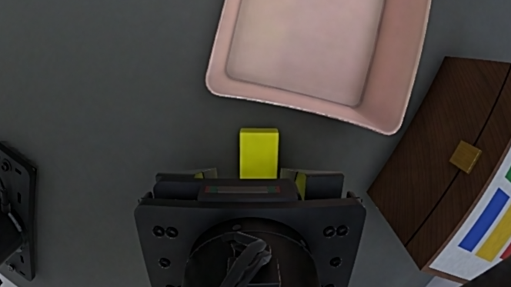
Operator: does the gripper need to shift right to line up with point (138, 26)
(Y/N)
Robot: N
Operator: To get point (413, 274) straight ahead of the gripper, up or down in its camera view?
Robot: Down
Operator: Tell me the distance between the camera and point (138, 26). Measure in centimetres.
Robot: 20.6cm
Operator: How far must I push the gripper forward so the fingertips line up with point (413, 274) (centimetres)?
Robot: 0.8cm
Operator: Looking at the image, how far left or right of the fingertips is point (413, 274) (centimetres)?
Robot: Right by 19.3cm
Operator: wrist camera vertical offset from the tool axis to point (138, 26)
Measure in centimetres.
Robot: Up by 11.7cm
